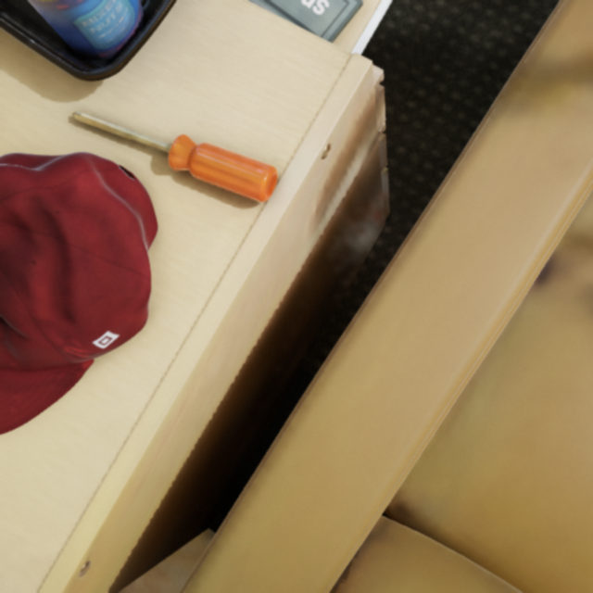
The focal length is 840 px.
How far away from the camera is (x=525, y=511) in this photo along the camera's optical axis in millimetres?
902

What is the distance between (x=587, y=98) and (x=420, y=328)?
23.5 cm

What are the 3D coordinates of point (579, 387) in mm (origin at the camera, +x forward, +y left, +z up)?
(900, -303, -98)

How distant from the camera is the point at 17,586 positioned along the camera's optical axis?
0.671 m

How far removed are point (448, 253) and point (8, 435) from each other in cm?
39.1

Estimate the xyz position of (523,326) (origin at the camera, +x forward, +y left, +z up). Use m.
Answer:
(0.925, -0.251, -0.033)

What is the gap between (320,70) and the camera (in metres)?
0.692

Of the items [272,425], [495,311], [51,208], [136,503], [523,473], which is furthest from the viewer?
[272,425]

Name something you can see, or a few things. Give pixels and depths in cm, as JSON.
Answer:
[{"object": "orange screwdriver", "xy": [238, 176], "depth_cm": 65.6}]

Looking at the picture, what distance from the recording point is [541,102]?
2.287 feet

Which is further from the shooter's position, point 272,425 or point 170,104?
point 272,425

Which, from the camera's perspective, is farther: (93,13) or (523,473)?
(523,473)

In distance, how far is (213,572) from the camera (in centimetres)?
68.9

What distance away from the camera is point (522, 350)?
3.022 feet

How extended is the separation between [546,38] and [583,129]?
85mm

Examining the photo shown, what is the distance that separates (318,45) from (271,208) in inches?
5.60

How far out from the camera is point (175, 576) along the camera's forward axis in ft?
3.335

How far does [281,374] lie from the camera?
1140 millimetres
